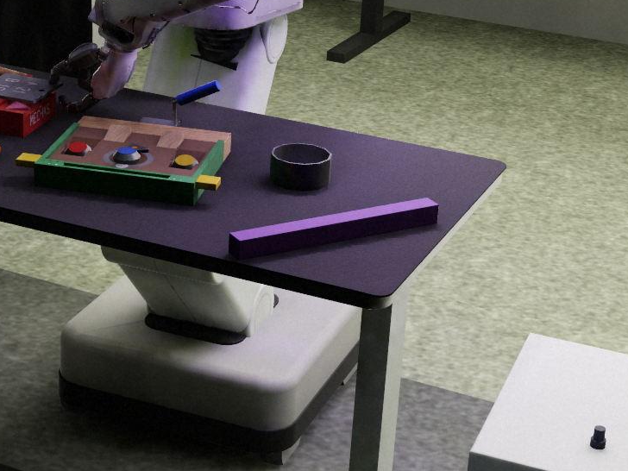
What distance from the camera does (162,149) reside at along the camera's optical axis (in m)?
2.633

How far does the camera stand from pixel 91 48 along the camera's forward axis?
2783 millimetres

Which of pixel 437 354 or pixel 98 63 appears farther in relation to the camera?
pixel 437 354

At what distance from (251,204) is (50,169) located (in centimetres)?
32.2

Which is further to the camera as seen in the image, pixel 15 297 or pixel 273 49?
pixel 15 297

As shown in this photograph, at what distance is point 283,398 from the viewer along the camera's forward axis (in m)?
3.162

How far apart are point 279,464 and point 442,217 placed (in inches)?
35.37

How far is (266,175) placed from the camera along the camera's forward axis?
104.29 inches

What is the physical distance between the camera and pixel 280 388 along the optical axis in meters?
3.152

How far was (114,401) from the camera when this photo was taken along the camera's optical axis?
326.9 cm

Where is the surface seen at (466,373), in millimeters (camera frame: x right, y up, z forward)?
(341, -309, 3653)

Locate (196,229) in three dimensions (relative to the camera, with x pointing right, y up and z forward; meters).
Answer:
(-0.177, 0.008, 2.426)

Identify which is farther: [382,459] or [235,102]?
[235,102]

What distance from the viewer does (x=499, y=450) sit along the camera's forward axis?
2351mm

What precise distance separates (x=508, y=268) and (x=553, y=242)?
0.233 m

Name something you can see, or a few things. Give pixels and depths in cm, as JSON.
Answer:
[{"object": "round open container", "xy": [308, 176], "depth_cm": 258.6}, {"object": "rectangular board", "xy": [63, 176], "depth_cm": 252.8}, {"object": "slate", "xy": [13, 90], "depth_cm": 281.5}, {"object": "purple bar", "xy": [381, 223], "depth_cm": 244.5}]

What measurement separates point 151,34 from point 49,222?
478 mm

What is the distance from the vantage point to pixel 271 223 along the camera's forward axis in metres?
2.465
